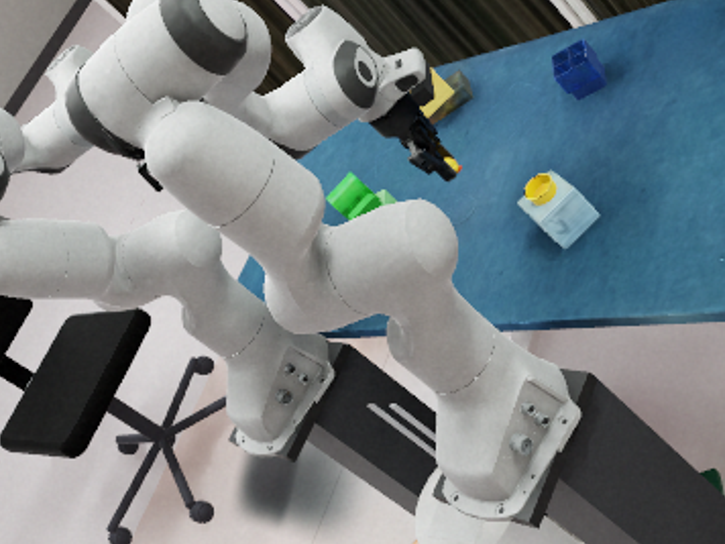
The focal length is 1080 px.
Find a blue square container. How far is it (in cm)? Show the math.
Pixel: (587, 70)
Edge pixels: (565, 49), (591, 93)
Apparent size = sqrt((591 - 565)^2 + (93 - 49)^2) = 51 px
Physical size ≈ 8.5 cm
Distance = focal length * physical size / apparent size = 1080 * 8.5 / 51 = 180.0 cm
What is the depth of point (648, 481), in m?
1.458
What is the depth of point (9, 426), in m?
3.071
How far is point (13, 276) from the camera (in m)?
1.409
